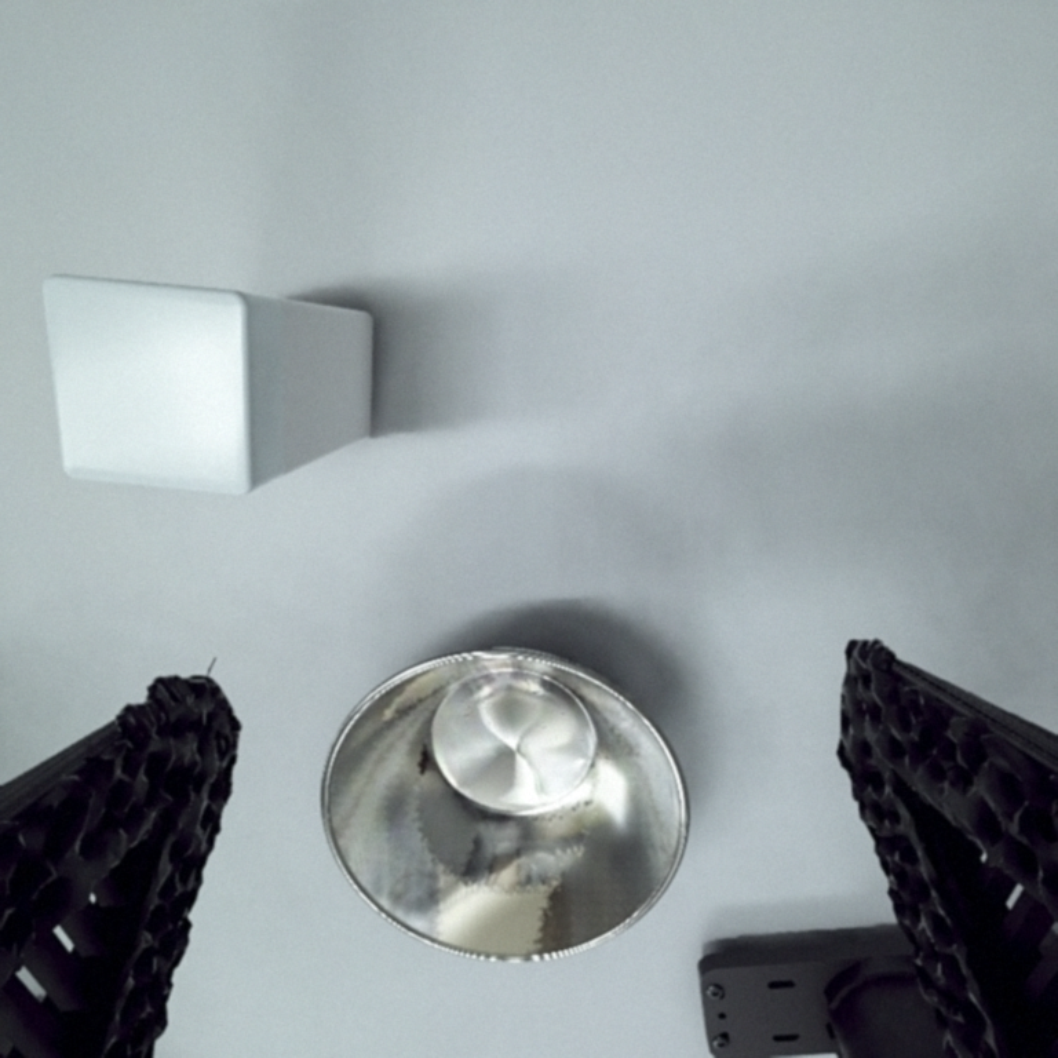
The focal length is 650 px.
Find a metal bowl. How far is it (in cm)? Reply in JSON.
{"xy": [460, 790], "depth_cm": 36.9}
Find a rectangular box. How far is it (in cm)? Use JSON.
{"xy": [188, 429], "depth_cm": 19.3}
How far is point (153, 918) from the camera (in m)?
0.080
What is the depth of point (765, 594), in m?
0.329
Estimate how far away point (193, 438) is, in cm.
19.4
